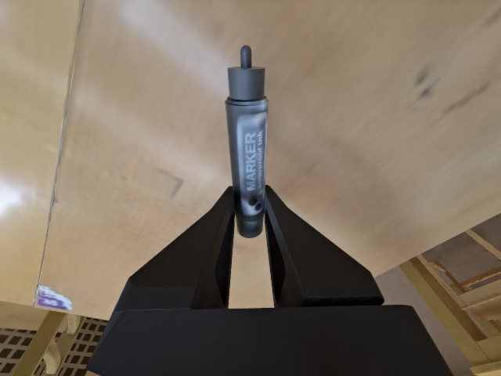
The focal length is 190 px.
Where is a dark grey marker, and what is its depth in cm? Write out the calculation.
Location: (250, 176)
Endpoints: (246, 44), (246, 237)
Size in the image = 237 - 44 = 193 px
Actual size ≈ 10.1 cm
Distance = focal length * actual size / size in the image = 190 * 10.1 / 193 = 9.9 cm
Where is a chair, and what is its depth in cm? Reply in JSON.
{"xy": [50, 356], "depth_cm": 58.1}
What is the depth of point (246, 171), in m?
0.09
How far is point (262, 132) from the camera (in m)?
0.08
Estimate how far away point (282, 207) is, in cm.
8.4
